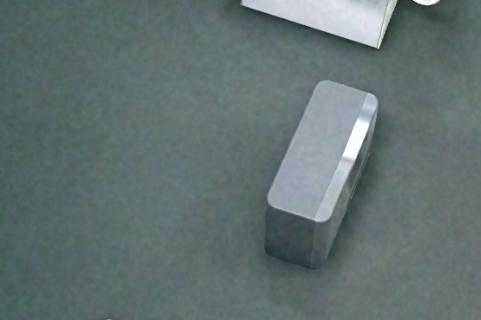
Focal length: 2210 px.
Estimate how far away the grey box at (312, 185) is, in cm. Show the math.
Real span ≈ 11.2 cm
Edges: (282, 260), (353, 87)
Span in pixels = √((353 − 282)² + (260 − 87)²) = 187 px
Distance from the camera = focal length × real span ÷ span in pixels = 2210 × 11.2 ÷ 187 = 132.4 cm
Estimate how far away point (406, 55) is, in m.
1.407
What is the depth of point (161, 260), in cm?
130.9
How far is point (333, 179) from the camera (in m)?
1.285
